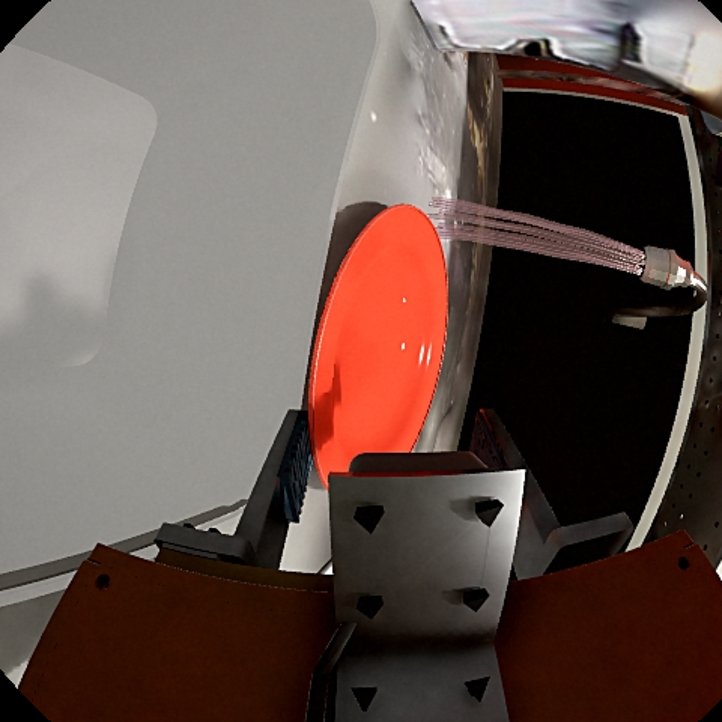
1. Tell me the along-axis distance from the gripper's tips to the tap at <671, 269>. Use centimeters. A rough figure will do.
9 cm.
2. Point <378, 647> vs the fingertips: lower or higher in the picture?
Lower.
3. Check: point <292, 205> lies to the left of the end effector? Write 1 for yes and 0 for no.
1
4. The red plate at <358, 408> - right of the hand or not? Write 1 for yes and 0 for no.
0
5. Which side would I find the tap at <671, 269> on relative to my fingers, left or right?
Right.
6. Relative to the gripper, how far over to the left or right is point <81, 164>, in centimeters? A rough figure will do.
Left by 25 cm.
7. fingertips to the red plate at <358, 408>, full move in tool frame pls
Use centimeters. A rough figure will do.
Left by 2 cm, down by 2 cm, forward by 6 cm.
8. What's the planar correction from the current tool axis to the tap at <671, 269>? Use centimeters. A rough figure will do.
Right by 24 cm, up by 8 cm.
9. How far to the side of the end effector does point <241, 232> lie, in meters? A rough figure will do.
Left by 0.08 m.
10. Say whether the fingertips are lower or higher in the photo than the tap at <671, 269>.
Lower.
